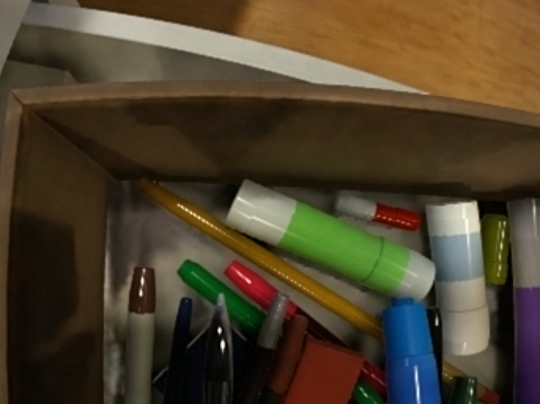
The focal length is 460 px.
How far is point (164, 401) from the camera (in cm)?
15.8
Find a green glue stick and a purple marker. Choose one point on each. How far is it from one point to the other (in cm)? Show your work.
Green glue stick: pixel (268, 206), depth ≈ 15.7 cm
Purple marker: pixel (529, 389), depth ≈ 14.5 cm
Offset across the image ≈ 12.3 cm
Depth offset = 15.7 - 14.5 = 1.2 cm
Distance = sqrt(offset across the image^2 + depth offset^2) = sqrt(12.3^2 + 1.2^2) = 12.4 cm
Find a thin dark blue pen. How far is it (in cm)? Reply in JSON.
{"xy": [178, 348], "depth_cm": 15.6}
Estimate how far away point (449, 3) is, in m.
0.675
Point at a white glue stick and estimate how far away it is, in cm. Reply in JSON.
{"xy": [463, 335], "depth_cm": 15.3}
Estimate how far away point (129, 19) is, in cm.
19.0
